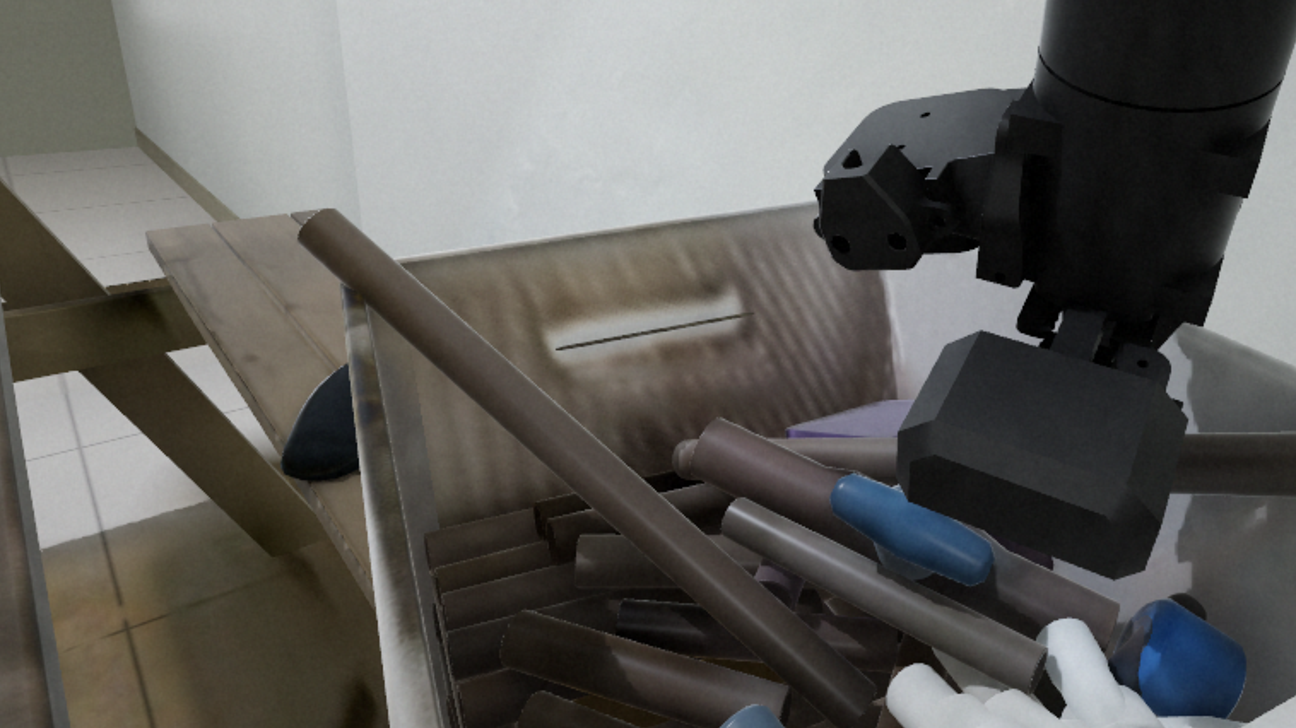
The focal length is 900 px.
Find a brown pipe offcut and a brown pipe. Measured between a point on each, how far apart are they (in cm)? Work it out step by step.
Brown pipe offcut: at (638, 686), depth ≈ 33.2 cm
Brown pipe: at (483, 376), depth ≈ 35.5 cm
Gap in the image plane ≈ 13.0 cm
Depth gap = 35.5 - 33.2 = 2.3 cm
Straight-line distance = sqrt(gap in the image plane^2 + depth gap^2) = sqrt(13.0^2 + 2.3^2) = 13.2 cm
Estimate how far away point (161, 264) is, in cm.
101.3
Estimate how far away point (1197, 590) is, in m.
0.348
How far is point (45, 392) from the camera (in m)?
1.565
